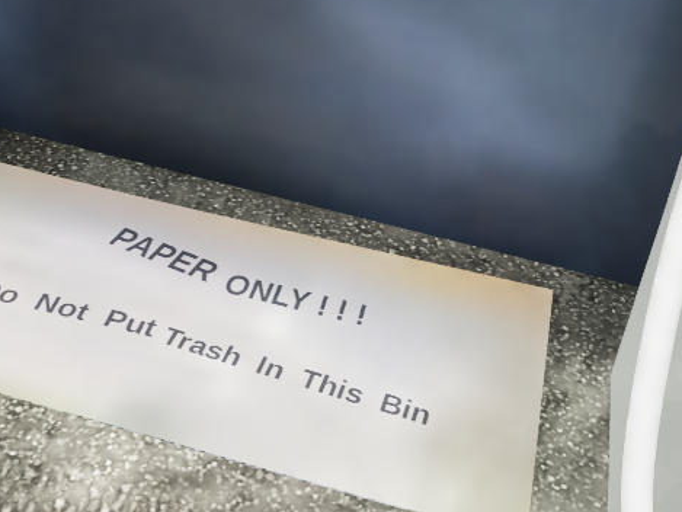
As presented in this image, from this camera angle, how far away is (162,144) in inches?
17.69

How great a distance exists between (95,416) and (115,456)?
1.8 cm

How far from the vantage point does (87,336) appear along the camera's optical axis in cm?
37.5

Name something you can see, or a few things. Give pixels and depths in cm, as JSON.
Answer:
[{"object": "paper sign", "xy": [186, 362], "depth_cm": 37.0}]

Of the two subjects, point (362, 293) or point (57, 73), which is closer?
point (362, 293)

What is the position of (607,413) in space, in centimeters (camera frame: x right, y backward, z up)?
(10.6, -37.4, -6.3)

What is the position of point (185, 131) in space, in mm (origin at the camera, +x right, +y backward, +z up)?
(-72, -440, 58)

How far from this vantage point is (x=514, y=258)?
43.6 cm

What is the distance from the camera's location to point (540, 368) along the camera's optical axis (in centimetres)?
38.5

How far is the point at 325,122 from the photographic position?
416 millimetres

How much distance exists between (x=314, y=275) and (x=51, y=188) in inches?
5.14

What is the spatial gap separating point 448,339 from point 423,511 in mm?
83

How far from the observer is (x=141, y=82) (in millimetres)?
428

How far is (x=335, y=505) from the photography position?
33.3cm

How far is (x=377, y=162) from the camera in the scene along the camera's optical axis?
16.64 inches

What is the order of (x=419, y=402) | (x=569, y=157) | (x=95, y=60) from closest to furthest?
(x=419, y=402), (x=569, y=157), (x=95, y=60)

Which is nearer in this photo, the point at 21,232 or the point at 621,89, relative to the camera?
the point at 621,89

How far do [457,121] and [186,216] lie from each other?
130mm
